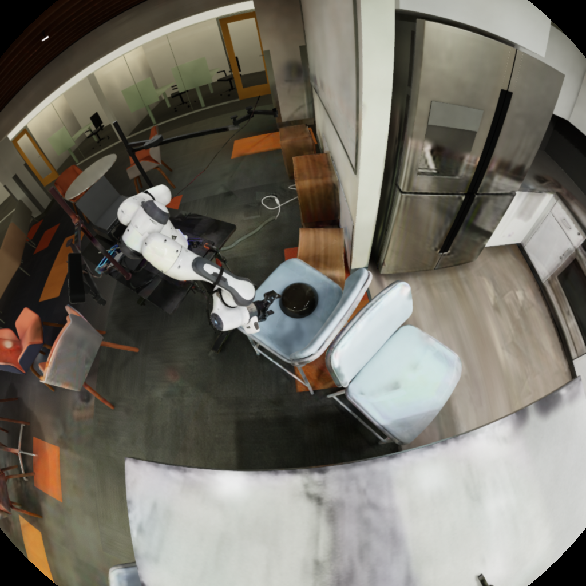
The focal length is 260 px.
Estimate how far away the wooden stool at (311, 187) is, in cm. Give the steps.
True size ≈ 33.7 cm
Edges: (296, 189), (338, 185)
Apparent size = sqrt((338 - 296)^2 + (189 - 185)^2) = 42 px
Distance from the camera = focal length * true size / apparent size = 260 * 33.7 / 42 = 208.6 cm
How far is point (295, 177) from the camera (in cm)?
198.8
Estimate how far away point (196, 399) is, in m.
1.684
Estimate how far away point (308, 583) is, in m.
0.415
